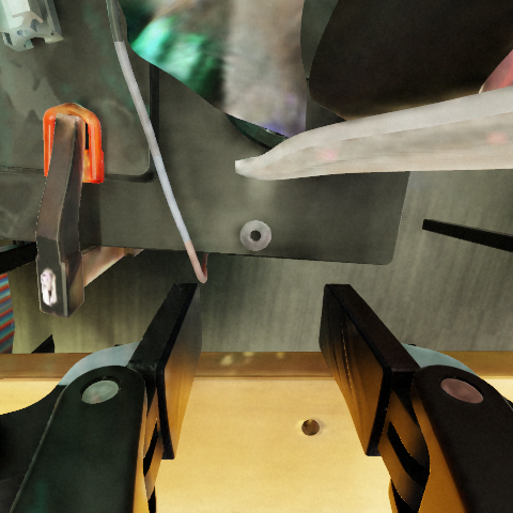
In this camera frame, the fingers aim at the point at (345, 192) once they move up.
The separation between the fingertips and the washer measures 10.3 centimeters.
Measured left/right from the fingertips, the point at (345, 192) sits 5.8 centimeters right.
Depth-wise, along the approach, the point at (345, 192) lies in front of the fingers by 10.7 centimeters.
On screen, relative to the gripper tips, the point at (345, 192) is higher.
